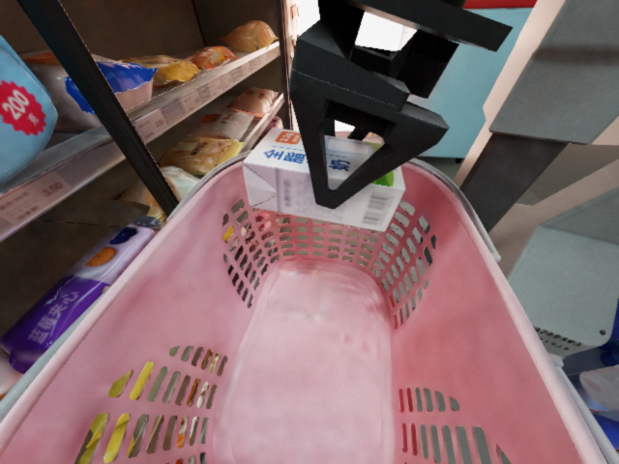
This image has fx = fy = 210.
What's the range from the camera to the tan cake packet near column 250, row 30?
Answer:
The tan cake packet near column 250, row 30 appears at a camera distance of 712 millimetres.
As seen in the photo, which lies farther from the camera: the pink plastic basket near column 310, row 380 or the spot at column 116, row 378?
Answer:
Of the pink plastic basket near column 310, row 380 and the spot at column 116, row 378, the one sitting further away is the pink plastic basket near column 310, row 380.
Please determine how far apart the spot at column 7, row 244 and the spot at column 432, row 335 are.
Answer:
A string stretched from the spot at column 7, row 244 to the spot at column 432, row 335 would measure 705 millimetres.
In this picture, how far from the camera is the spot at column 14, row 291?
Answer:
The spot at column 14, row 291 is at a depth of 312 millimetres.
From where the camera sits, does the spot at column 7, row 244 lie nearer than the spot at column 432, row 335?
Answer:
no
How much is the distance from the pink plastic basket near column 310, row 380 to the spot at column 116, row 378?
Answer:
Measured point to point, the pink plastic basket near column 310, row 380 and the spot at column 116, row 378 are 242 millimetres apart.
Which object has the greater depth, the spot at column 146, row 91 or the spot at column 331, row 49?
Answer:
Of the spot at column 146, row 91 and the spot at column 331, row 49, the one sitting further away is the spot at column 146, row 91.
